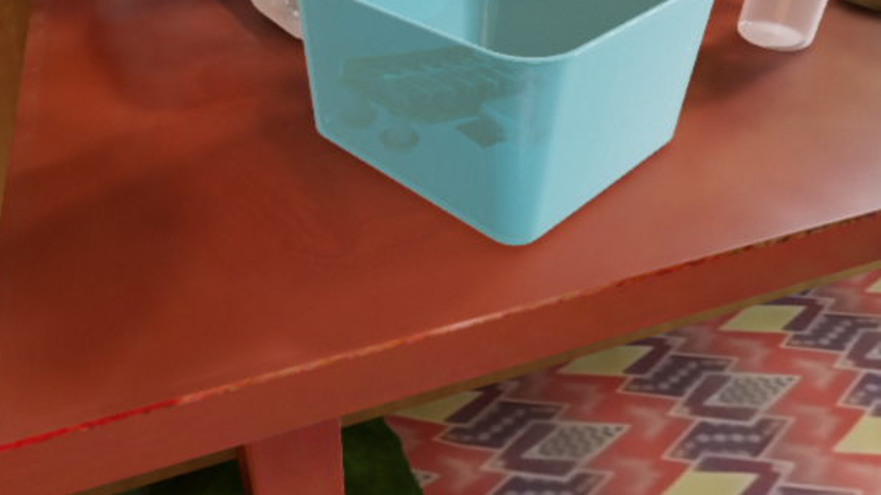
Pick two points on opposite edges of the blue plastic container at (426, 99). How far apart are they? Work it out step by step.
Actual span: about 12.6 cm
Edge pixels: (301, 25), (678, 117)
Span in pixels = sqrt((678 - 301)^2 + (117 - 25)^2) = 388 px
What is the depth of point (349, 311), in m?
0.199
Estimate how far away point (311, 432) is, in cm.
38.5
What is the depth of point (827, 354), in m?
1.270
